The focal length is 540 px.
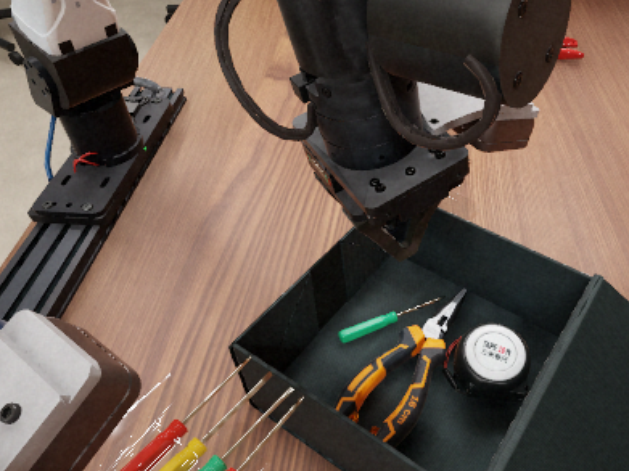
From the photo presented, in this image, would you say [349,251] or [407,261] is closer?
[349,251]

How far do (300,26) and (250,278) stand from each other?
0.298m

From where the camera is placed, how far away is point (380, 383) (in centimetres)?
41.3

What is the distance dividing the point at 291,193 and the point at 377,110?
0.325 meters

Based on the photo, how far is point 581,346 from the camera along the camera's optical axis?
0.336m

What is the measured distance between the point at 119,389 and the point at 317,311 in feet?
0.881

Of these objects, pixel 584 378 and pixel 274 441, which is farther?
pixel 274 441

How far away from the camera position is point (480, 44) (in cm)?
17.9

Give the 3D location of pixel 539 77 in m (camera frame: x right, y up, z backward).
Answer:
(0.089, 0.062, -0.206)

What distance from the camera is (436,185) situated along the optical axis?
0.910ft

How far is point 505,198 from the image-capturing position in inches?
21.79

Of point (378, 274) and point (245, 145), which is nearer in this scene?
point (378, 274)

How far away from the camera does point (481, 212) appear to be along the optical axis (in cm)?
54.1

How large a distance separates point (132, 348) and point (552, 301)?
342 mm

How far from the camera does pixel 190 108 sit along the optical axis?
711 millimetres

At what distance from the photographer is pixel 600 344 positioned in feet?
1.119

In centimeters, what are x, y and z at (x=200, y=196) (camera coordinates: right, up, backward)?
(-11.7, 4.0, -58.9)

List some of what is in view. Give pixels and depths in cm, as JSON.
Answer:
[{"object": "small green screwdriver", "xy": [345, 338], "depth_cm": 43.6}]
